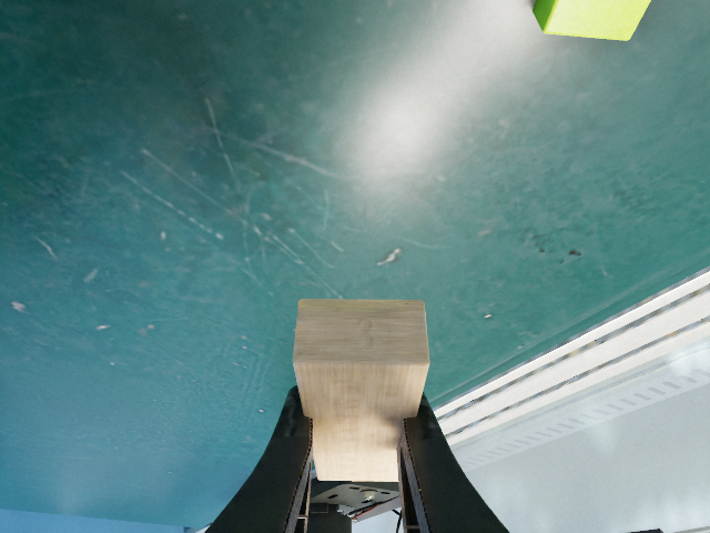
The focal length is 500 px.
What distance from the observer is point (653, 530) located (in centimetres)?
71.2

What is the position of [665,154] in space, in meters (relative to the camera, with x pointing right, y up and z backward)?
(0.113, 0.041, -0.180)

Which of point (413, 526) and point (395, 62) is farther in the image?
point (395, 62)

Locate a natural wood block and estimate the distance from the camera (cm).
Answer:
(377, 370), 8.9 cm

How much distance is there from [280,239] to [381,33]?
0.097 m

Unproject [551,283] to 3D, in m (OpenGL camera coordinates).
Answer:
(0.096, -0.008, -0.242)

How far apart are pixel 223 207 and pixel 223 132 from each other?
0.036 m

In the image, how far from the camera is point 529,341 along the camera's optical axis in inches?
11.27

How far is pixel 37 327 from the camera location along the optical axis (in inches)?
10.42

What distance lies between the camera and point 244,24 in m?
0.141

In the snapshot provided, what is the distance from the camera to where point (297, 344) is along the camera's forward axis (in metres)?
0.090

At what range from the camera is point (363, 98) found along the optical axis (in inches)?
6.30

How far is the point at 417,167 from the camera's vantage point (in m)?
0.183

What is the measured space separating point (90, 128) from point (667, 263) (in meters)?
0.248

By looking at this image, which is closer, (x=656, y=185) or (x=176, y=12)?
(x=176, y=12)

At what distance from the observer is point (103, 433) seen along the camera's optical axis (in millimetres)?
389

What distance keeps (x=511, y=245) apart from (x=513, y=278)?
0.025 metres

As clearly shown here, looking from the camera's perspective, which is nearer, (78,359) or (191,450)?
(78,359)
